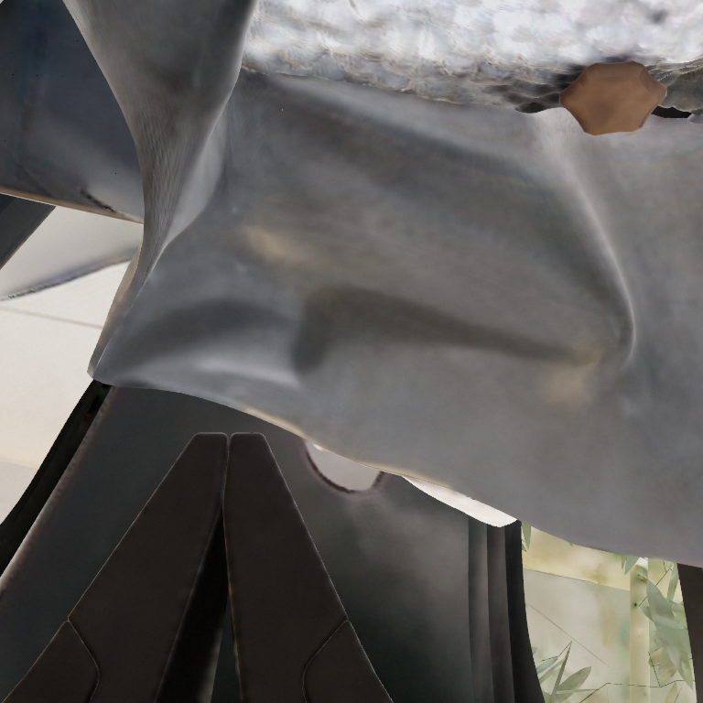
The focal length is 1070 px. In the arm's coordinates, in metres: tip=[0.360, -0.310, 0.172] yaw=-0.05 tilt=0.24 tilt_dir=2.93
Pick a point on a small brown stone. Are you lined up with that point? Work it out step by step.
Small brown stone: at (611, 99)
Spot straight below the gripper: (427, 13)
Offset right in the image ≈ 0.045 m
Offset up in the image ≈ -0.008 m
Image right, in the arm's axes = (cos(yaw), sin(yaw)) = (cos(-0.05), sin(-0.05)) = (0.999, -0.050)
Image up, in the arm's axes = (-sin(yaw), cos(yaw)) = (0.050, 0.999)
Move = offset right × image right + offset up × image up = 0.045 × (0.999, -0.050) + (-0.008) × (0.050, 0.999) = (0.045, -0.010) m
Goal = tip + move = (0.360, -0.310) + (0.045, -0.010) = (0.405, -0.320) m
Length of the move = √(0.045² + (-0.010)²) = 0.046 m
Lined up (within 0.02 m)? 0.046 ≥ 0.02, so no
